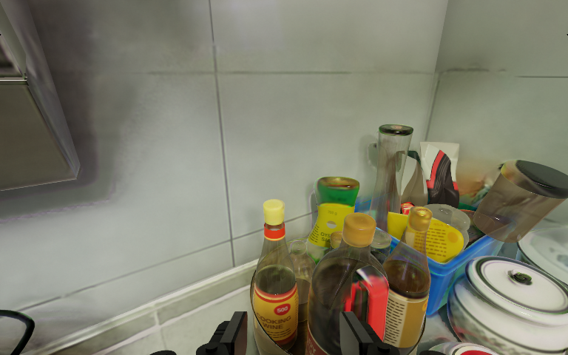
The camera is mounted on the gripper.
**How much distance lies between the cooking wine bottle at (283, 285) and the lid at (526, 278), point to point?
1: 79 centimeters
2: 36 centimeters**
2: 36 centimeters

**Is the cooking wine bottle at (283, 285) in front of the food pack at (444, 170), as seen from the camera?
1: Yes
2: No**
1: Yes

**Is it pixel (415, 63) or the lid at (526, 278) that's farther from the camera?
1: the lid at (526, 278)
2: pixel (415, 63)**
2: pixel (415, 63)

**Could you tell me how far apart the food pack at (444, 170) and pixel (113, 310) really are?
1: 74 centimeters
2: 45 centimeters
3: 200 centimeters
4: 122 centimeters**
1: 74 centimeters

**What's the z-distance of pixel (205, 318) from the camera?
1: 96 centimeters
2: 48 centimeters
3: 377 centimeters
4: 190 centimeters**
2: 48 centimeters

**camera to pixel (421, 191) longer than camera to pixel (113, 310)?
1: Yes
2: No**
1: Yes

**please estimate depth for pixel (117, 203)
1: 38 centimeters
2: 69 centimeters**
1: 38 centimeters

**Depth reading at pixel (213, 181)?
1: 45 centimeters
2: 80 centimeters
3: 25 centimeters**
1: 45 centimeters

